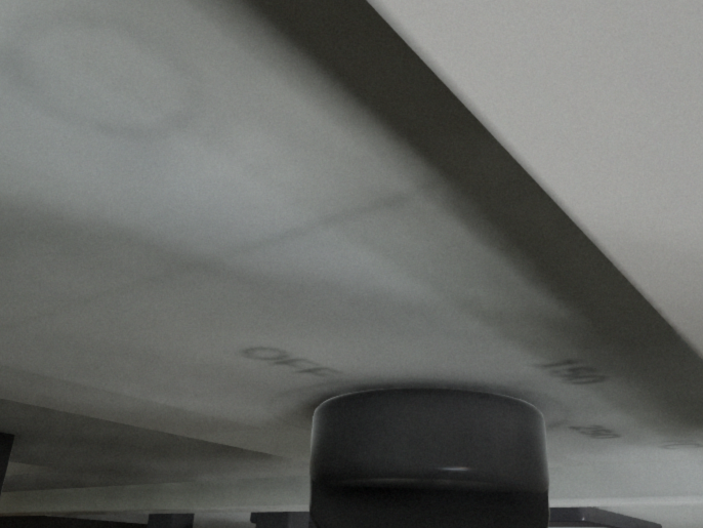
Q: How far is the spot at pixel <41, 164> from where the picture was taken? A rough figure will do.
A: 5 centimeters.
Q: Which is closest to the camera between the oven knob @ <401, 470> and the spot at pixel <104, 31>?
A: The spot at pixel <104, 31>.
Q: Give the range difference of the spot at pixel <509, 397> relative to the spot at pixel <271, 337>. A rough figure will do.
A: 2 centimeters.
Q: Could you work out the distance between the oven knob @ <401, 470> and the spot at pixel <246, 509>? A rough figure will do.
A: 15 centimeters.
